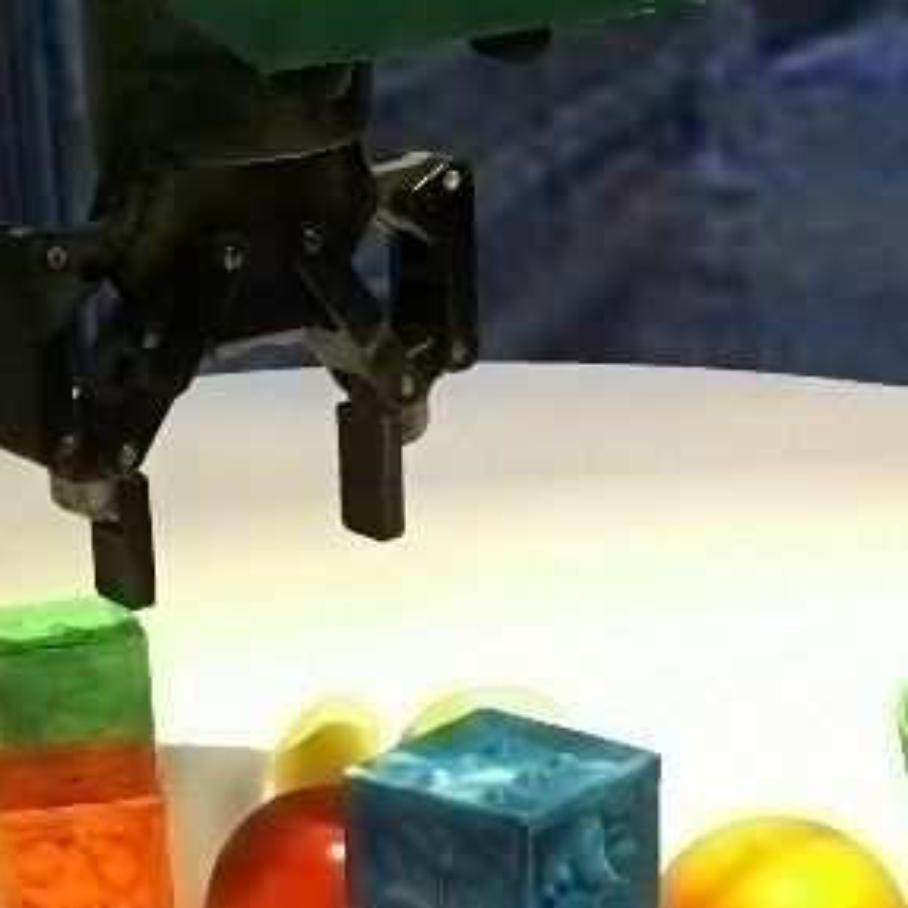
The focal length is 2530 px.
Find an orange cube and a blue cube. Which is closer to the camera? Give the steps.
Orange cube: at (71, 824), depth: about 73.4 cm
Blue cube: at (514, 824), depth: about 56.6 cm
Depths: 56.6 < 73.4
Closer to the camera: blue cube
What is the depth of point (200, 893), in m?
0.794
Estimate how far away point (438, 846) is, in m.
0.589
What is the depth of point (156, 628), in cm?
103.3
